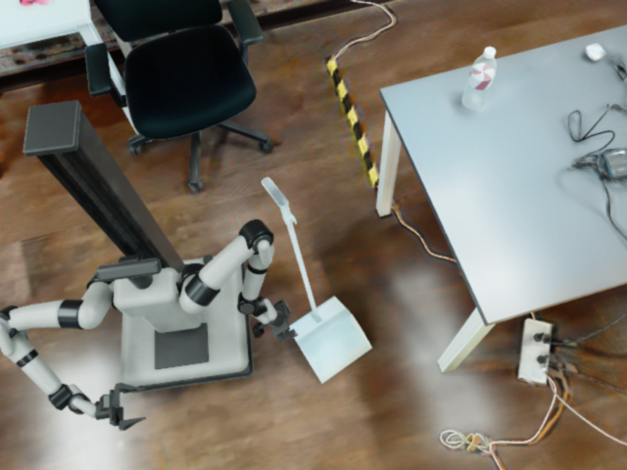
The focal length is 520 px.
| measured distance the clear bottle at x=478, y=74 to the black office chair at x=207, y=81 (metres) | 1.11 |
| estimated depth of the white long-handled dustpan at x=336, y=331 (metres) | 2.13 |
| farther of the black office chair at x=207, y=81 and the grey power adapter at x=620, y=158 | black office chair |
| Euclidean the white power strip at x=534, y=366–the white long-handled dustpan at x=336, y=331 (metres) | 0.77 |
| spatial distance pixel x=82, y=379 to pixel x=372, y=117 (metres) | 1.77 |
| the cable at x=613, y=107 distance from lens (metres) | 1.61 |
